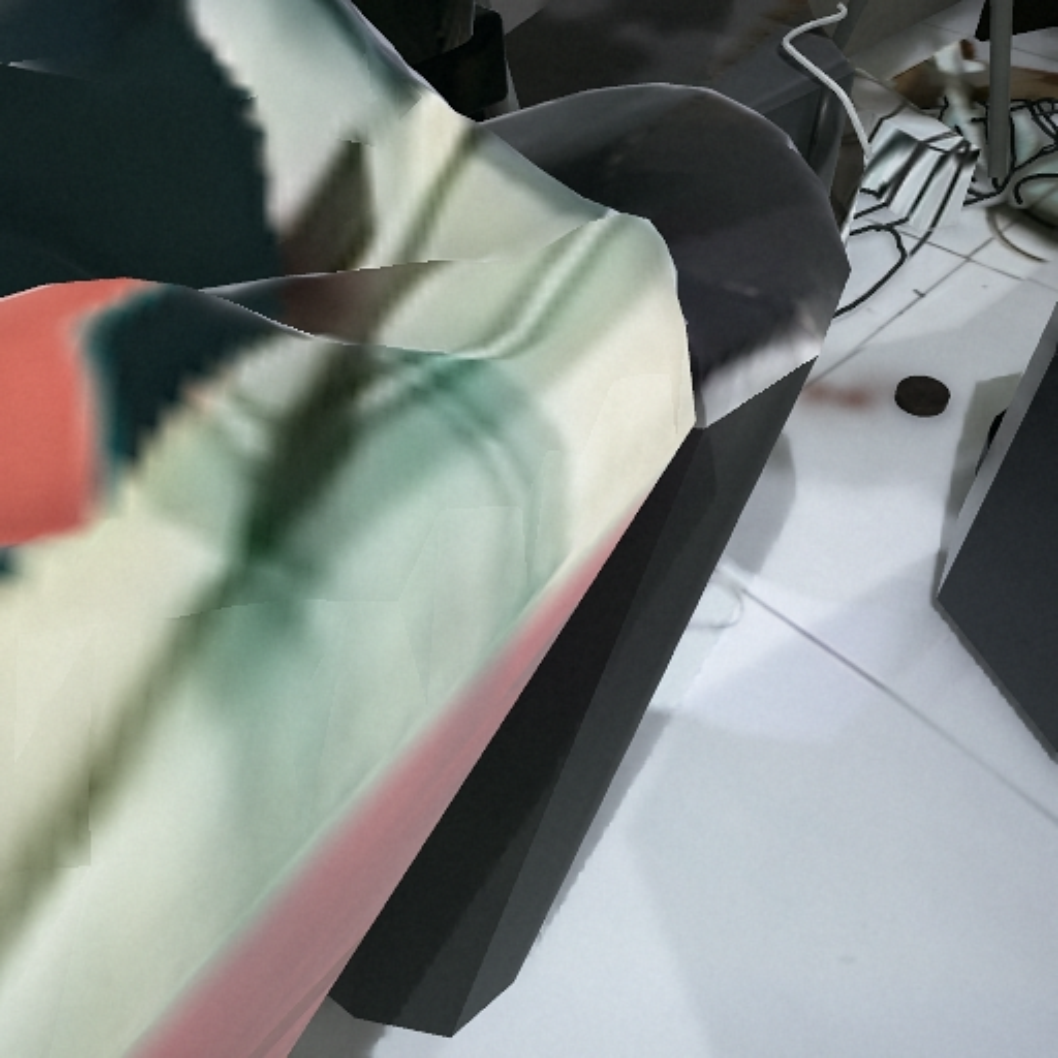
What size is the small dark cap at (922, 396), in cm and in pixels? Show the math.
Actual size ≈ 4.5 cm
Edge pixels: (895, 396), (950, 396)
Size in the image = 950 - 895 = 55 px
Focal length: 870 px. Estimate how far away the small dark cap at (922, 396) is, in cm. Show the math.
Depth = focal length * actual size / size in the image = 870 * 4.5 / 55 = 71.2 cm
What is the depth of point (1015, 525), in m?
0.499
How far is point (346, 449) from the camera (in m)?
0.108
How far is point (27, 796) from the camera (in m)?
0.079
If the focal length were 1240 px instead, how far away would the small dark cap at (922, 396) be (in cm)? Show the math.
Depth = focal length * actual size / size in the image = 1240 * 4.5 / 55 = 101.5 cm
